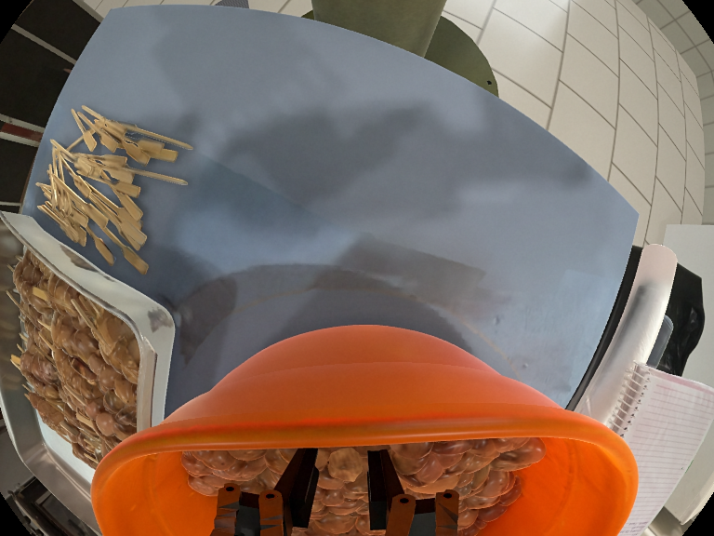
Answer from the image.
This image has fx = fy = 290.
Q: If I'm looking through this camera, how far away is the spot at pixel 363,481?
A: 16.6 cm
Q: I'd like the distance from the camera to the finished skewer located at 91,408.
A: 17.2 cm
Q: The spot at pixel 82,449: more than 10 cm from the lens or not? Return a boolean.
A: true
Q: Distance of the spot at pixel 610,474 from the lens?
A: 7.6 cm
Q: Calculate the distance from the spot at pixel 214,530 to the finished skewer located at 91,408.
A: 22.9 cm
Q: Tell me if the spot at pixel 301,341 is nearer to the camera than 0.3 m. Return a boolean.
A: true
